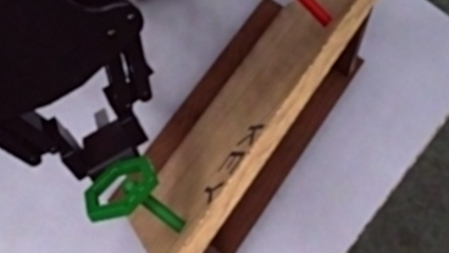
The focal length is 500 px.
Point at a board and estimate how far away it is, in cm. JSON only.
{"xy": [251, 148], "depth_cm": 21.5}
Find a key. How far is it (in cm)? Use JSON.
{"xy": [122, 155], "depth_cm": 23.5}
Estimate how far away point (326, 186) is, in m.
0.394
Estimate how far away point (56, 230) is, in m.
0.383
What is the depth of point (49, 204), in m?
0.389
